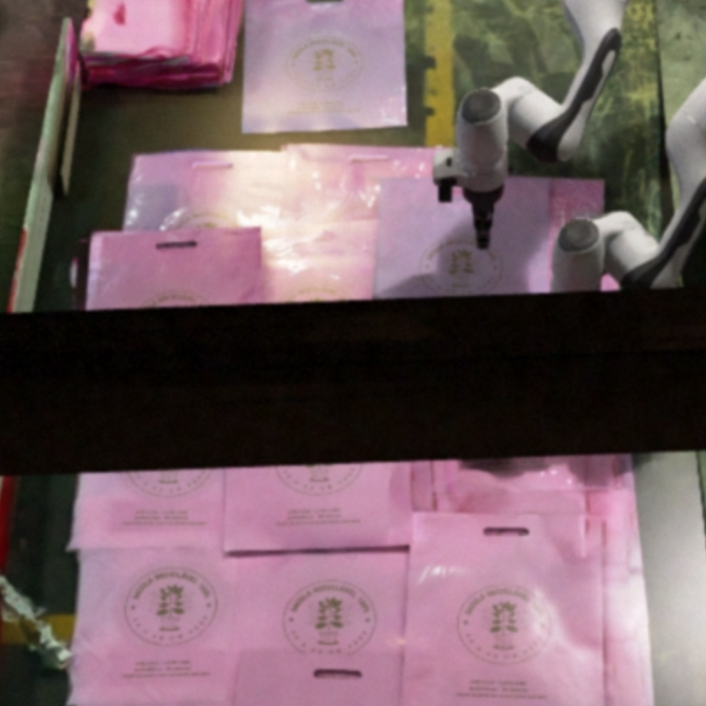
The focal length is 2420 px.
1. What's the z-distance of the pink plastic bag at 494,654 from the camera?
13.0ft
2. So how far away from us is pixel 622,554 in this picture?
13.4ft
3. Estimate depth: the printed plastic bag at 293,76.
15.9ft
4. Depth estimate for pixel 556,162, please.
13.6ft
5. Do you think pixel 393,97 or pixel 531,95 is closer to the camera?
pixel 531,95
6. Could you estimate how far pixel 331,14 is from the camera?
16.2ft
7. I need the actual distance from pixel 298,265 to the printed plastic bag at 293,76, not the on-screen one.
1.6ft
